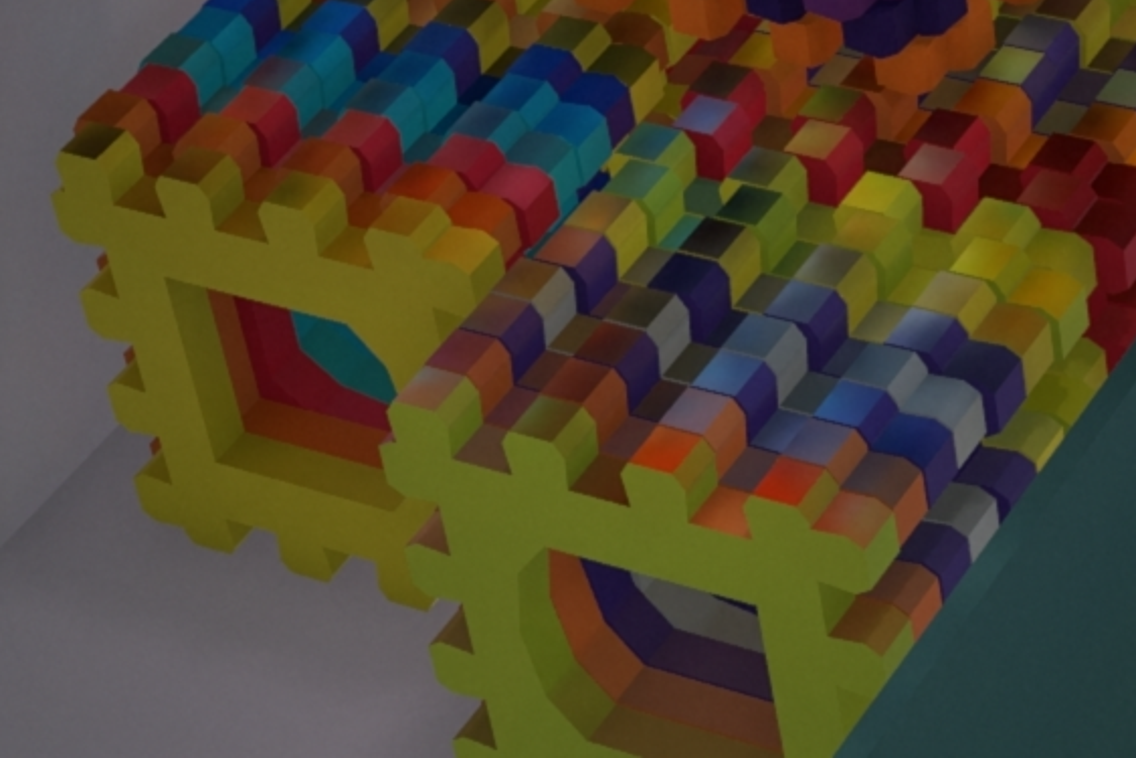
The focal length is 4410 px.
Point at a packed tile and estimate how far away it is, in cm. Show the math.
Position in the image: (1070, 310)
Edge pixels: (972, 240), (1081, 336)
Span in pixels = sqrt((1081 - 972)^2 + (336 - 240)^2) = 145 px
Actual span ≈ 1.2 cm
Distance = focal length * actual span / span in pixels = 4410 * 1.2 / 145 = 36.5 cm
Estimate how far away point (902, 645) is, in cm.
36.4
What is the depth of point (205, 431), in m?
0.425
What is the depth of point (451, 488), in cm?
37.7
